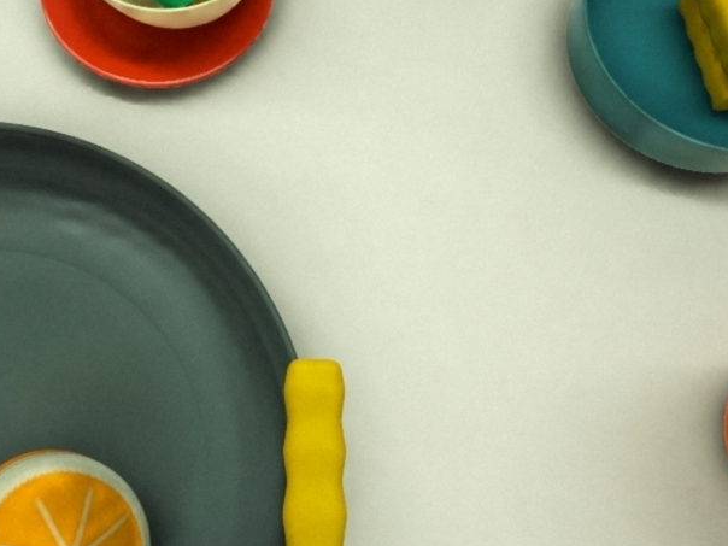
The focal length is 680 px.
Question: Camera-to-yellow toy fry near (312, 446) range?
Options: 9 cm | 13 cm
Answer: 13 cm

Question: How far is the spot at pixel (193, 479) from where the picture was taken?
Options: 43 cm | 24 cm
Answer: 24 cm

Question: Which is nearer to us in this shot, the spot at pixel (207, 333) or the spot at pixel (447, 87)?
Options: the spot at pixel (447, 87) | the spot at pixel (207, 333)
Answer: the spot at pixel (207, 333)

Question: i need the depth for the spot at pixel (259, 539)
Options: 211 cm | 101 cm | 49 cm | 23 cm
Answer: 23 cm

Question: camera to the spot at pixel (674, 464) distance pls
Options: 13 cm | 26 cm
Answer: 26 cm

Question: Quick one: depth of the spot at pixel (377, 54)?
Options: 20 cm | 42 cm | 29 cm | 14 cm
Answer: 29 cm

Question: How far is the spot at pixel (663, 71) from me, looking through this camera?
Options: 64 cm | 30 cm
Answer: 30 cm

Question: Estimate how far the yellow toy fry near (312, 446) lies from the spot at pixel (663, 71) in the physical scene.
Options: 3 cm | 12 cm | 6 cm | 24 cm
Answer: 24 cm

